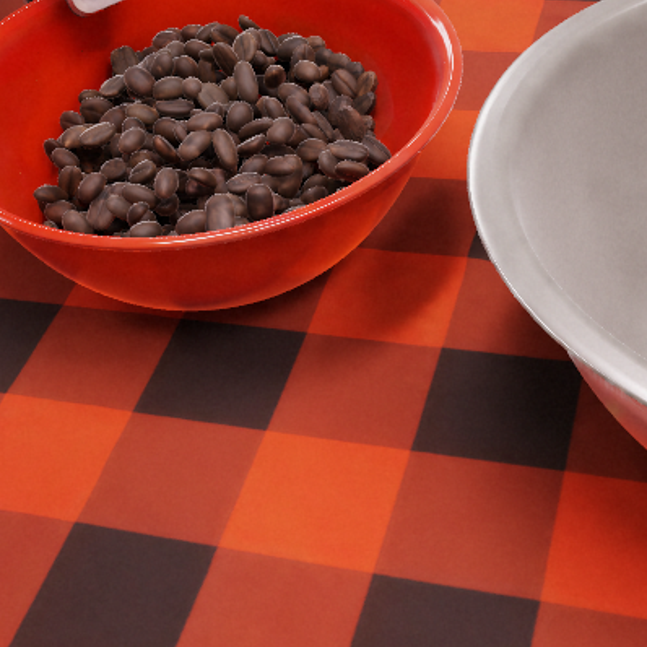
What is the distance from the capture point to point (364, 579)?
11.25 inches

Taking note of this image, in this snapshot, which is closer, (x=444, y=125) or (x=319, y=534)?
(x=319, y=534)

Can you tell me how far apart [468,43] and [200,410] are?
0.679ft

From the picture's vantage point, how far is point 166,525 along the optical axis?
11.90 inches

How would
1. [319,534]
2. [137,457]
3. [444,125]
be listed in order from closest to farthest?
[319,534] < [137,457] < [444,125]

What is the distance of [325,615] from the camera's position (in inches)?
10.99

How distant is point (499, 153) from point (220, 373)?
0.108m

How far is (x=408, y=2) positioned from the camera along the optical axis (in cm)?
38.0

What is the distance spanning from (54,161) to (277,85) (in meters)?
0.078

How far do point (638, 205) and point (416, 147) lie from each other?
71 millimetres

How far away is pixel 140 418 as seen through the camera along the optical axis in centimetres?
33.1

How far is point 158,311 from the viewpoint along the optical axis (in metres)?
0.364

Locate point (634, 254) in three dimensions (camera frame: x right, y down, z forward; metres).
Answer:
(0.089, -0.020, 0.342)

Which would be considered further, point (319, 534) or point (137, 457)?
point (137, 457)

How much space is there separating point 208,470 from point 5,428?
6.4 cm

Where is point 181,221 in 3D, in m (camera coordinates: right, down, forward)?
(-0.043, -0.031, 0.352)

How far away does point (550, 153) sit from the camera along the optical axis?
31.4 centimetres

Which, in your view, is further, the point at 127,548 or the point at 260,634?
the point at 127,548

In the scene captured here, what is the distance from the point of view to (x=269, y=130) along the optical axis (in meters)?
0.371

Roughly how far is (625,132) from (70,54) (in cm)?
19.0

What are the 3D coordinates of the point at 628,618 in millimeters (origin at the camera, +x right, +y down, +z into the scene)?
(71, 68, 273)

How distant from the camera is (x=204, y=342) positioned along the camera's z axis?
0.352 m

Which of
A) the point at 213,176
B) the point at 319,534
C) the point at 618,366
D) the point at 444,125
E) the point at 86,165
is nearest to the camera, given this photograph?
the point at 618,366
